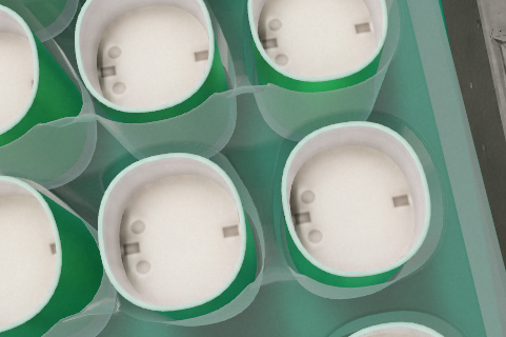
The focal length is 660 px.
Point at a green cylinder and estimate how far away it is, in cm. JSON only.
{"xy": [189, 212], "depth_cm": 13.7}
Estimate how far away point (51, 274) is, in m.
0.135
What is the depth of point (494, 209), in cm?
76.7
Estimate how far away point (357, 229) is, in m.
0.136
